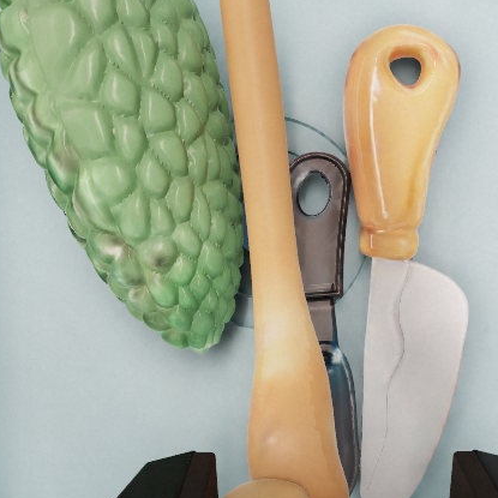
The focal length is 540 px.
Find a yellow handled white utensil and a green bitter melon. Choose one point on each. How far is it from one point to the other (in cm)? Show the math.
Yellow handled white utensil: pixel (394, 461), depth ~ 14.8 cm
Green bitter melon: pixel (135, 160), depth ~ 10.8 cm
Offset in the image plane ~ 9.2 cm
Depth offset = 14.8 - 10.8 = 4.0 cm
Distance = sqrt(offset in the image plane**2 + depth offset**2) = sqrt(9.2**2 + 4.0**2) = 10.0 cm
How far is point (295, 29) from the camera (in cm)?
14.7
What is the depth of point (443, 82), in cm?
13.3
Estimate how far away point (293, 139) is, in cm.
15.1
